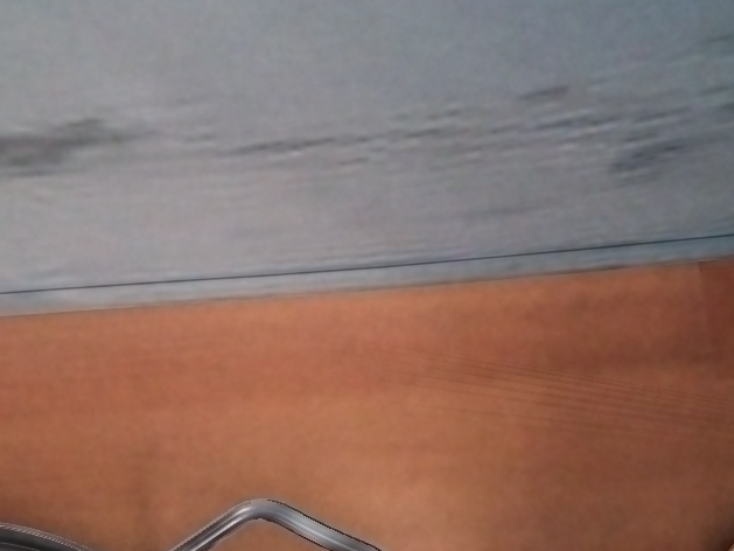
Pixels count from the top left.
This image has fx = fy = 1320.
[INFO] the spot at pixel x=607, y=315 depth estimate (mm): 215
[INFO] camera-to-spot at pixel x=608, y=423 distance (mm): 211
[INFO] measured distance the spot at pixel x=622, y=389 to the spot at pixel x=607, y=315 (mm): 12
[INFO] the spot at pixel x=501, y=536 depth estimate (mm): 206
[INFO] distance from camera to the spot at pixel x=162, y=483 (mm): 209
[INFO] the spot at pixel x=384, y=520 z distance from camera (mm): 207
[INFO] depth at the spot at pixel x=664, y=344 (mm): 214
